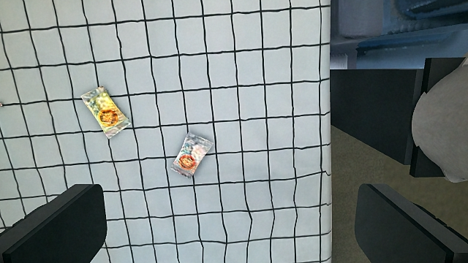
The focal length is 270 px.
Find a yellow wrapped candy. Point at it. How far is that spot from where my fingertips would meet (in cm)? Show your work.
Where the fingertips would meet: pixel (230, 201), depth ≈ 9.7 cm
Yellow wrapped candy: pixel (98, 101), depth ≈ 36.6 cm
Forward = object depth − fingertip depth = 36.6 − 9.7 = 26.9 cm
Right of the fingertips ≈ -18.3 cm
Down from the fingertips ≈ -6.5 cm
Distance = √(forward² + right² + down²) = √(26.9² + (-18.3)² + (-6.5)²) = 33.2 cm
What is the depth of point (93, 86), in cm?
37.1
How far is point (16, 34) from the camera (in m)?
0.354
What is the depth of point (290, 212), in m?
0.418
